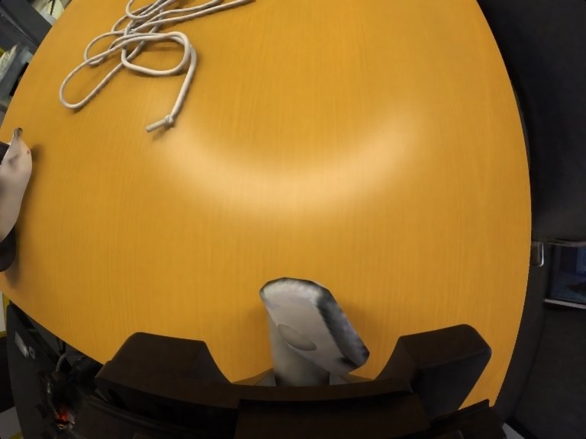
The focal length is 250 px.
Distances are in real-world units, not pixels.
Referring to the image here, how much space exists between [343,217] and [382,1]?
11.88 inches

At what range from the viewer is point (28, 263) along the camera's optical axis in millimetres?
207

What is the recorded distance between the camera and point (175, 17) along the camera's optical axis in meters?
0.227

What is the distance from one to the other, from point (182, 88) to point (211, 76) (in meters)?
0.032

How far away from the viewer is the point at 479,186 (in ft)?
0.661

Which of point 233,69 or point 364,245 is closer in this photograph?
point 364,245

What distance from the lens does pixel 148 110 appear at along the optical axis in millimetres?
220

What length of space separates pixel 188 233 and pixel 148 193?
0.194ft

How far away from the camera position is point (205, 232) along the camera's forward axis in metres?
0.204

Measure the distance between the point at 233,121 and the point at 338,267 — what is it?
0.158m

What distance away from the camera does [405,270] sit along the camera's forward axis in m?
0.196

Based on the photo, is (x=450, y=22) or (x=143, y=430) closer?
(x=143, y=430)

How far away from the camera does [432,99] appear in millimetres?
212

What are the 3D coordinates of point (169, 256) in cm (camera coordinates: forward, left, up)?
(20.3, 10.9, -3.3)

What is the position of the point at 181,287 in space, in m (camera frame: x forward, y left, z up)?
(0.200, 0.097, -0.060)

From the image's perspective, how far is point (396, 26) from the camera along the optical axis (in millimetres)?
225
